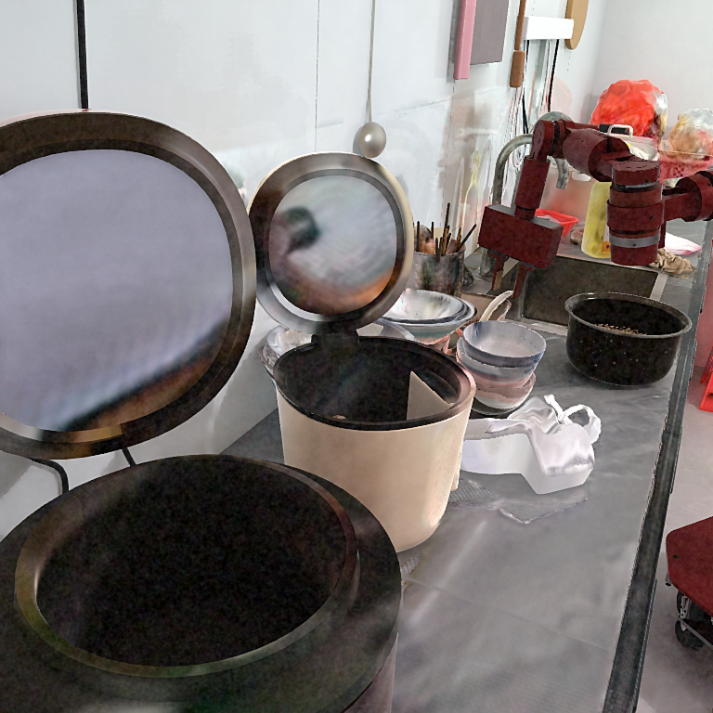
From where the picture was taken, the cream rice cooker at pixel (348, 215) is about 89 cm away.
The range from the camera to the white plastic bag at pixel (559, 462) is 97 cm.
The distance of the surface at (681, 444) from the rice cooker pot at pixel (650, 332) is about 150 cm.
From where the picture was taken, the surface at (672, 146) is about 280 cm away.
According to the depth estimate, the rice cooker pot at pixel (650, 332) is 137 cm from the camera.
